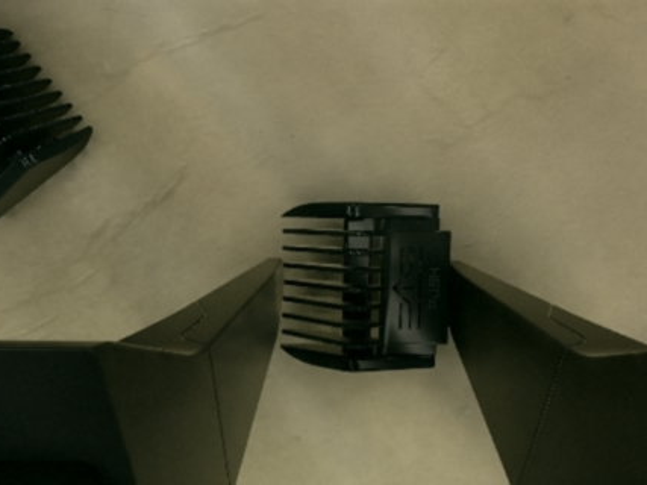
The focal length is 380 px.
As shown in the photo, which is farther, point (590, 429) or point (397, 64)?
point (397, 64)

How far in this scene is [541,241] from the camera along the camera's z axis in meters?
0.13

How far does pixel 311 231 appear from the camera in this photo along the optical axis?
0.10m

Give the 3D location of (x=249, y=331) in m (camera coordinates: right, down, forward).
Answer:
(-0.015, 0.018, 0.078)

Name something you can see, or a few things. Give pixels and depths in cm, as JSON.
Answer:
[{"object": "black clipper guard comb", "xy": [412, 319], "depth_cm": 10.4}]

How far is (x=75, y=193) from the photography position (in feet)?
0.45

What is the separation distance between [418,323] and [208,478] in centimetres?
6.3

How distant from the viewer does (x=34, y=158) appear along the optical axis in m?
0.12

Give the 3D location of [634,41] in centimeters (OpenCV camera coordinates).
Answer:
(11.0, -7.1, 12.7)

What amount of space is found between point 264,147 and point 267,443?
0.351 ft

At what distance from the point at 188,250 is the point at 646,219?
0.542 feet

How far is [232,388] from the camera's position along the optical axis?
2.79 inches

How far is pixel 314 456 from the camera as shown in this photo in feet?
0.46

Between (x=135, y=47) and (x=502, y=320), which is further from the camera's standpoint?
(x=135, y=47)

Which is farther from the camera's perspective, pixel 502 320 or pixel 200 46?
pixel 200 46

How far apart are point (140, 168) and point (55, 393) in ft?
0.36

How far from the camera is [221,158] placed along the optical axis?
134 millimetres

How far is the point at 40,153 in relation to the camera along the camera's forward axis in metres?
0.12
